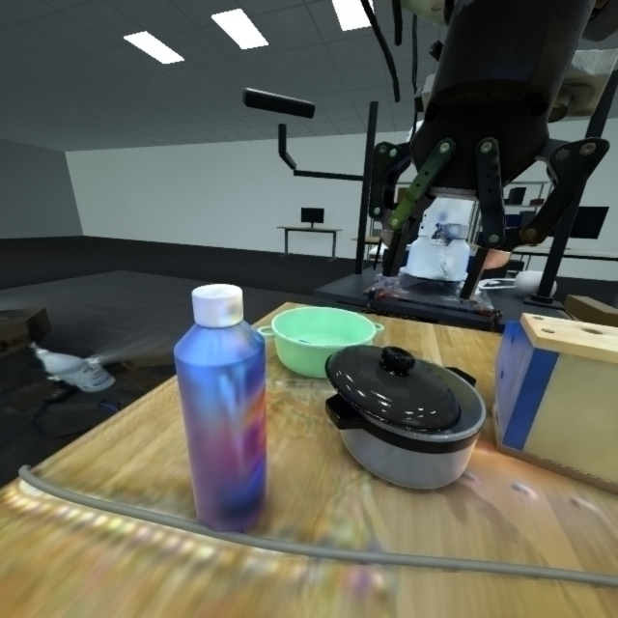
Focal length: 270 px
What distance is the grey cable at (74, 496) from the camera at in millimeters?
~194 mm.
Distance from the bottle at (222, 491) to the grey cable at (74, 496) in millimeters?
~124 mm.
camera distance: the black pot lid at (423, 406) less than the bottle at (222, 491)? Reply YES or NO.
NO.
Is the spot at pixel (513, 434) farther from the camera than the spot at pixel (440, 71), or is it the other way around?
The spot at pixel (513, 434).
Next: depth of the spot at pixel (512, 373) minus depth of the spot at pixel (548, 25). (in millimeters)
~127 mm.
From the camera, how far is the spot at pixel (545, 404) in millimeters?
~224 mm.
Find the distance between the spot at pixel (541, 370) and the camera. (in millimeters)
~219 mm.
